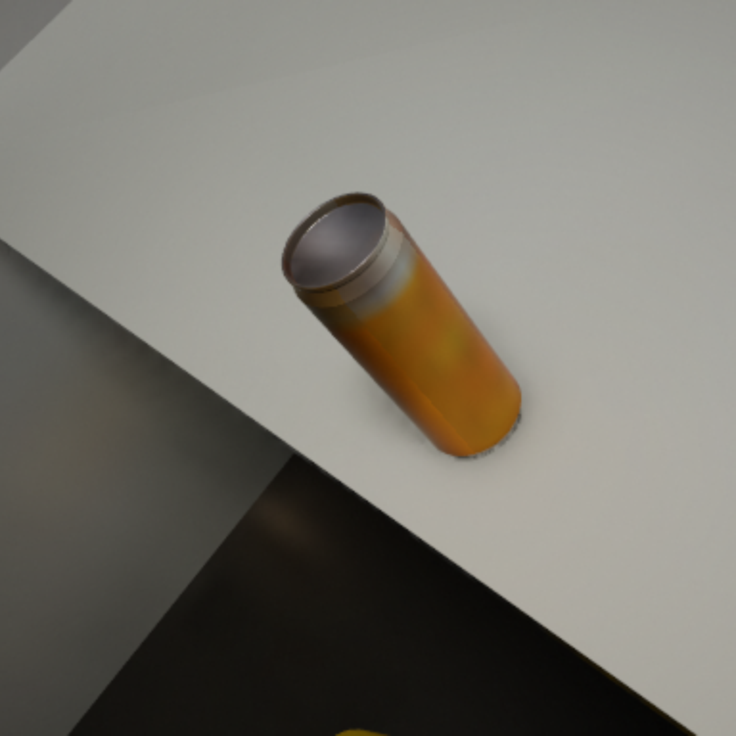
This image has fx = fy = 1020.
Operator: the orange drink can at column 418, row 349 broader than 2 centimetres
(Y/N)
Robot: Y
Operator: What is the depth value of the orange drink can at column 418, row 349 (cm)? Round it. Just the number.
Robot: 43
